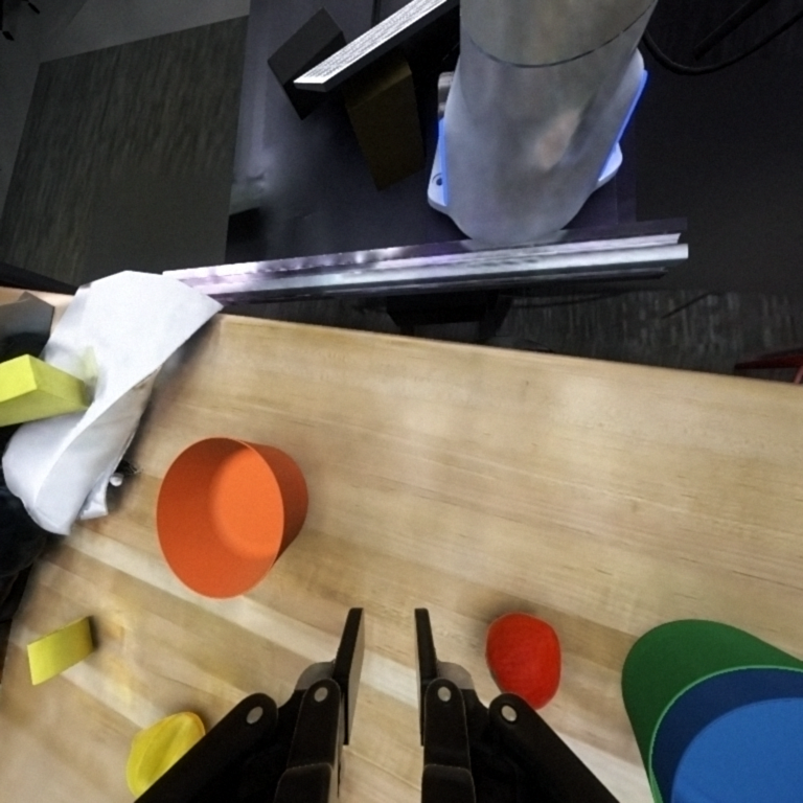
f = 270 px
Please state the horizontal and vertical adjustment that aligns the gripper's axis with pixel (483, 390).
Right 71 mm, up 123 mm
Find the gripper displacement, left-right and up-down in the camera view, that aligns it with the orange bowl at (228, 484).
Left 159 mm, up 37 mm
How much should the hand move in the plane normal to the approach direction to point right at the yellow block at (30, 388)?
Left 329 mm, up 127 mm
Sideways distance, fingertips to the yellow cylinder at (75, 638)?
Left 321 mm
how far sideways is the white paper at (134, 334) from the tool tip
Left 281 mm
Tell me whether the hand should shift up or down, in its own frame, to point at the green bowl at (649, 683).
Down
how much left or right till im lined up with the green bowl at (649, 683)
Right 144 mm
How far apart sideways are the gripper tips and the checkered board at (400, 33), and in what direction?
Right 5 mm
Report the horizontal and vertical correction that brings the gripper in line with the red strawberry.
Right 80 mm, down 37 mm
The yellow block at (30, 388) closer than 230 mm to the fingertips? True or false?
False
